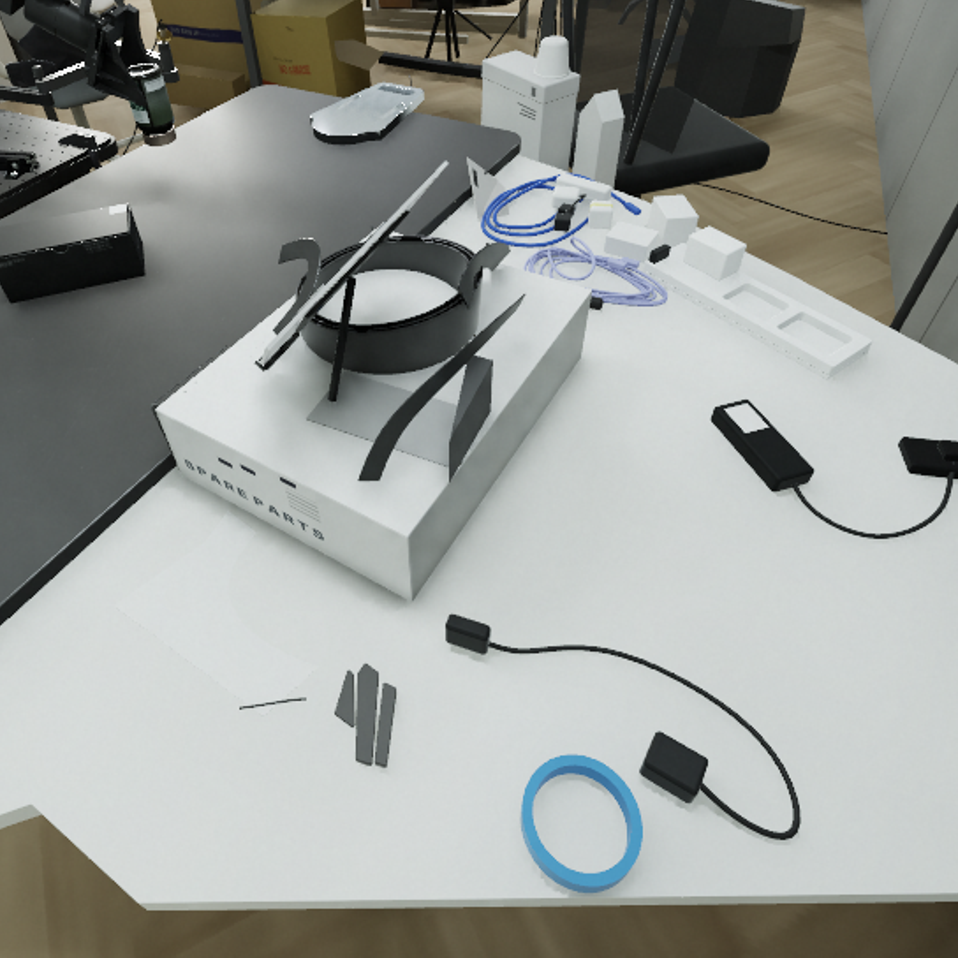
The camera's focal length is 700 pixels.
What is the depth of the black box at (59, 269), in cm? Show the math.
True size: about 21.1 cm
Opposite edges: (4, 292), (140, 238)
Size in the image = sqrt((140 - 4)^2 + (292 - 238)^2) = 146 px
Depth = focal length * true size / size in the image = 700 * 21.1 / 146 = 101.2 cm
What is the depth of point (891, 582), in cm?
67.3
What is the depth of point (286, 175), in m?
1.32
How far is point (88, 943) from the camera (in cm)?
108.5
